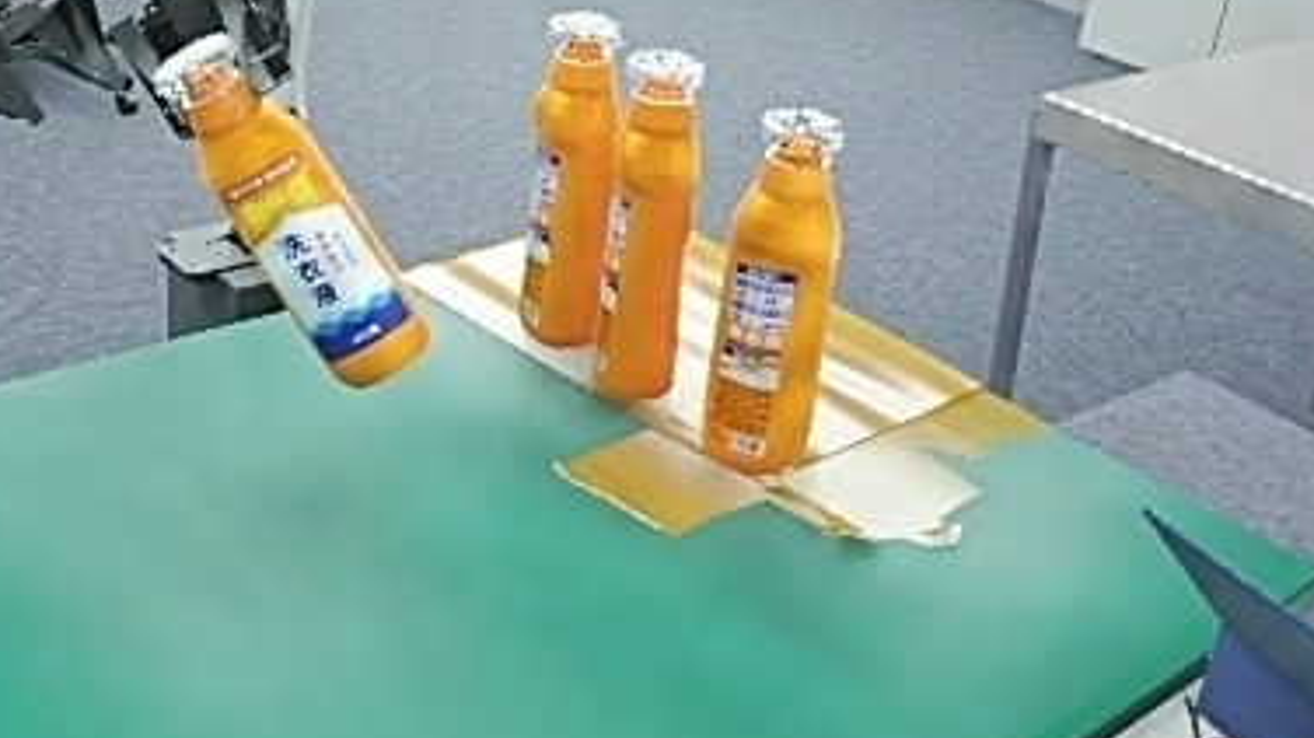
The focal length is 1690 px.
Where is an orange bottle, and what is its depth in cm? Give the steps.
Position in the image: (333, 253)
Edges: (219, 98), (396, 374)
Span in pixels = sqrt((396 - 219)^2 + (374 - 98)^2) = 328 px
Real span: about 25.8 cm
Depth = focal length * real span / span in pixels = 1690 * 25.8 / 328 = 132.9 cm
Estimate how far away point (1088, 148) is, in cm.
223.3
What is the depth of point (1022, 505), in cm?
139.8
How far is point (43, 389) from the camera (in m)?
1.382
